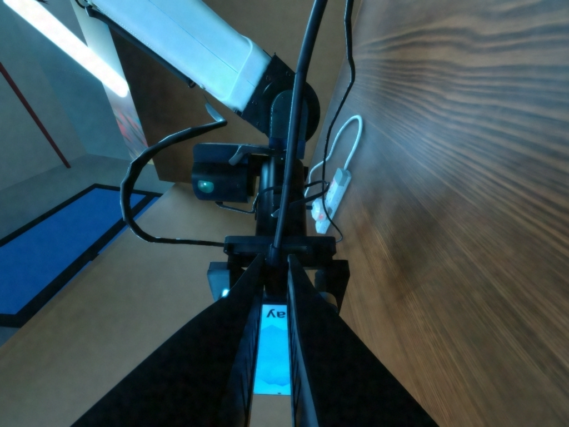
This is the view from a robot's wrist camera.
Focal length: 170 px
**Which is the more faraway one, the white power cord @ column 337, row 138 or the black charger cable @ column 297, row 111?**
the white power cord

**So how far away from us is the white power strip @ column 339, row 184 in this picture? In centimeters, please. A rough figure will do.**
approximately 44 cm

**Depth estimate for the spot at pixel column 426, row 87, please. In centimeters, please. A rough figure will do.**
approximately 25 cm

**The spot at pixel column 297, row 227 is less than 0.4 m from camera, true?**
yep

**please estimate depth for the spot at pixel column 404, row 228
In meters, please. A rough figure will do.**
approximately 0.25 m

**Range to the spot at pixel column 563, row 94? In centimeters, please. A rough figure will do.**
approximately 13 cm

